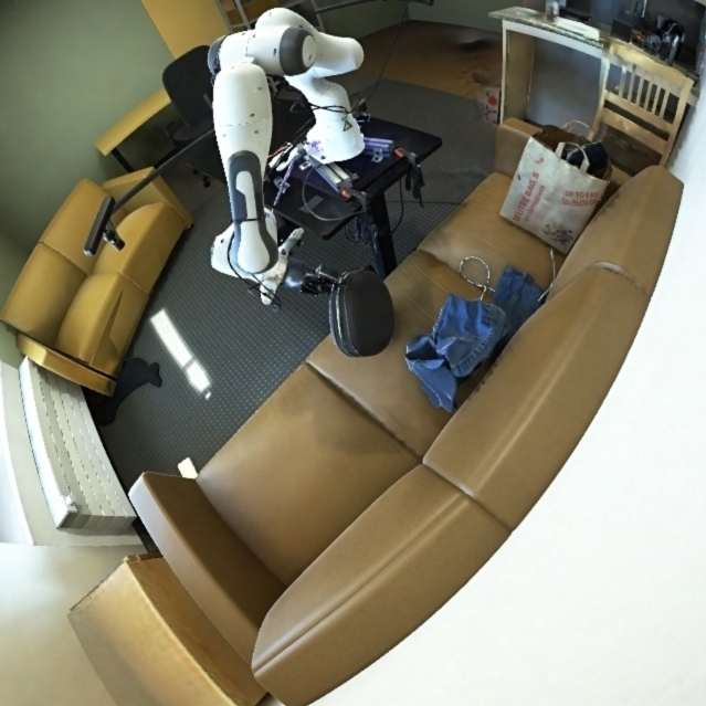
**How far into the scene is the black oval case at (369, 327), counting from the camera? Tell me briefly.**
Depth: 0.914 m.

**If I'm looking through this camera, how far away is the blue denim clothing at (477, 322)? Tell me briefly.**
Roughly 0.886 m.

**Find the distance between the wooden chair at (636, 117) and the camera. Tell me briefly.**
Roughly 1.042 m.

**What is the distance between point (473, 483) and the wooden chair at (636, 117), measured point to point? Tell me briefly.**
About 1.976 m apart.

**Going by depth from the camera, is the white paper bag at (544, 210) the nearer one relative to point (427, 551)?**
No

